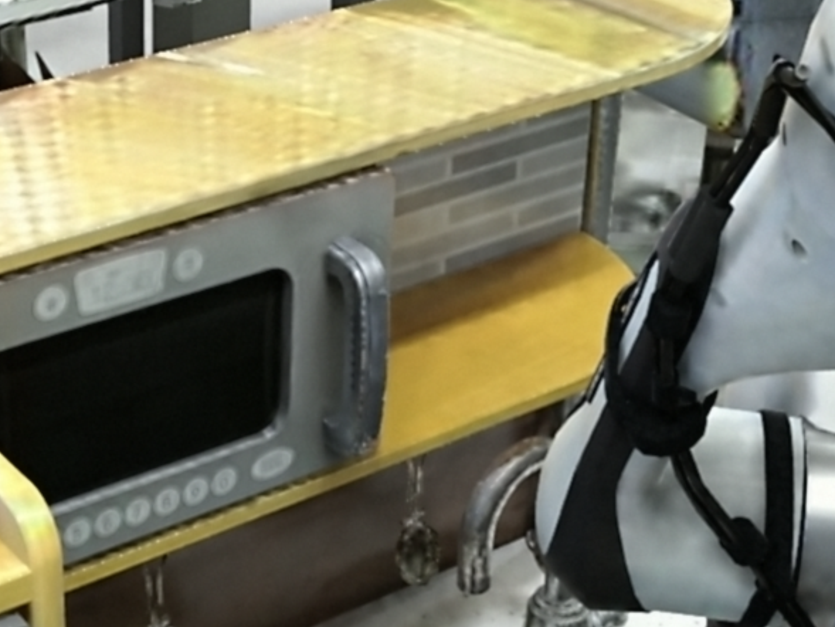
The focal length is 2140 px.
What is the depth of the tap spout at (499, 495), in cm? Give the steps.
Real size ≈ 9.2 cm
Endpoints: (459, 589), (524, 439)
Size in pixels = sqrt((524 - 459)^2 + (589 - 439)^2) = 163 px
Distance = focal length * real size / size in pixels = 2140 * 9.2 / 163 = 120.8 cm
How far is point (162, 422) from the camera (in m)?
1.014
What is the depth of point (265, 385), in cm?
104.4
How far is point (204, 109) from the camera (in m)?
1.049
